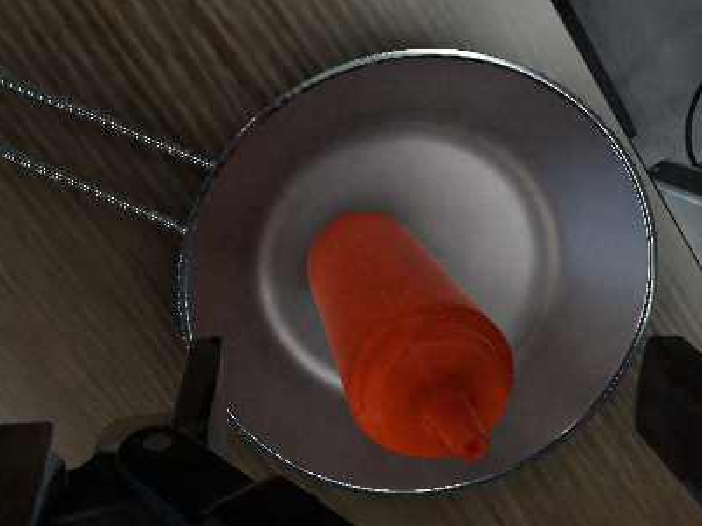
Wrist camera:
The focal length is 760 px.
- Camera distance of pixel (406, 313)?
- 15.4 centimetres
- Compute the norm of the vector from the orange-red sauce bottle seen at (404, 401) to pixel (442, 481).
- 10.4 centimetres
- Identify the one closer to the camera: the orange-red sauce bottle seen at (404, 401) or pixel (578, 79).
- the orange-red sauce bottle seen at (404, 401)
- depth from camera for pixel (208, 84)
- 22.1 centimetres
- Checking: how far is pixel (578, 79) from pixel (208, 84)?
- 10.9 centimetres
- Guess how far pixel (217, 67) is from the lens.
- 21.9 centimetres
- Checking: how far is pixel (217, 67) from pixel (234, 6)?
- 1.8 centimetres
